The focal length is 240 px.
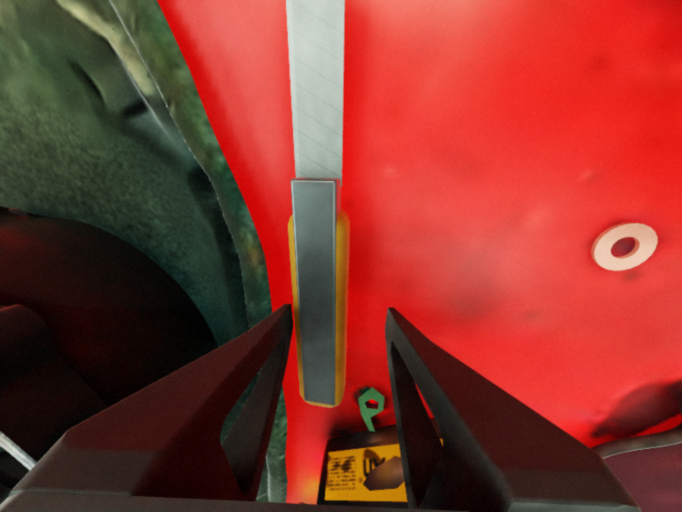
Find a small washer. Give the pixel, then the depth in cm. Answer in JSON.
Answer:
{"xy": [647, 248], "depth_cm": 8.6}

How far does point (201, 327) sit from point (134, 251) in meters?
0.046

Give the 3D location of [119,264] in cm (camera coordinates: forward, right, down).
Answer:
(9.9, -9.2, 0.3)

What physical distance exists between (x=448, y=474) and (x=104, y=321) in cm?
11.2

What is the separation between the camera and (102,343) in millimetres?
80

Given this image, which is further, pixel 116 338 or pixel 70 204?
pixel 70 204

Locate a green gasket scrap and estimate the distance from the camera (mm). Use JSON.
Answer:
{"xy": [367, 415], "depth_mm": 143}

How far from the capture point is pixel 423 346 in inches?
2.85

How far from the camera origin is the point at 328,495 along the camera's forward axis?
132 mm

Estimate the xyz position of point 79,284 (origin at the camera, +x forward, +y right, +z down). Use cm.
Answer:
(8.4, -9.2, 1.0)

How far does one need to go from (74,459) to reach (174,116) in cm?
9.6

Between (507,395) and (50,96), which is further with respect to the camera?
(50,96)

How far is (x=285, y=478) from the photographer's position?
6.77 inches

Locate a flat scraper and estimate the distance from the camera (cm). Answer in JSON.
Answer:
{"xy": [322, 44], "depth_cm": 7.5}

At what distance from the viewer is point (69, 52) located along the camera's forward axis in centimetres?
8.9

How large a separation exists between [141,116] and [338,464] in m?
0.202

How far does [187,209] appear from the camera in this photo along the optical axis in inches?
4.23

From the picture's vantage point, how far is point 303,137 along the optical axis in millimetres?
86

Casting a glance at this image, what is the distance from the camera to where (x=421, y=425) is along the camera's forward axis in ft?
0.272
